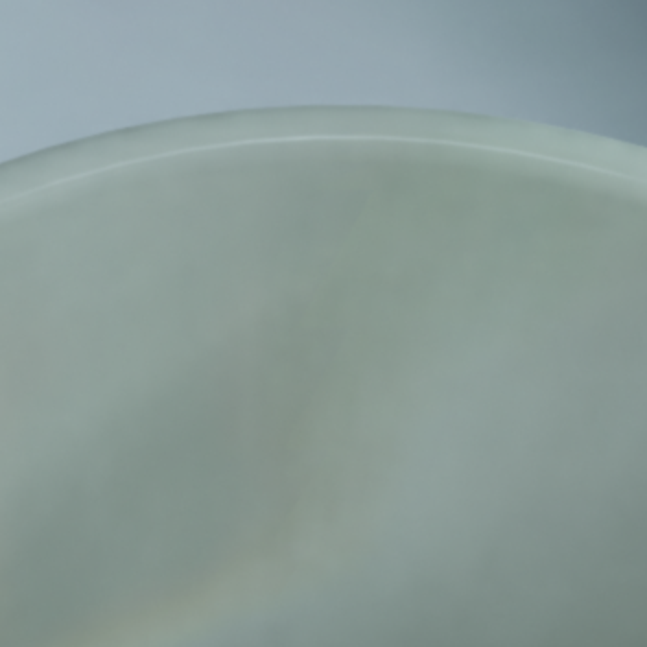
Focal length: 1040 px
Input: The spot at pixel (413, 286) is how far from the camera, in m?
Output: It's roughly 0.069 m from the lens.
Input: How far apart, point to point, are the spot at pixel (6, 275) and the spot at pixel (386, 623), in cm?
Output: They're about 6.4 cm apart.
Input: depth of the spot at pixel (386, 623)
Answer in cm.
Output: 10.8 cm from the camera.
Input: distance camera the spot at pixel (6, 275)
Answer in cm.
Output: I'd say 5.8 cm.
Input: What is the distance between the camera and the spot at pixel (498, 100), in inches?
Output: About 10.7 in from the camera.
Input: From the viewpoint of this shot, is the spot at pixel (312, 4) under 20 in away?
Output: Yes.
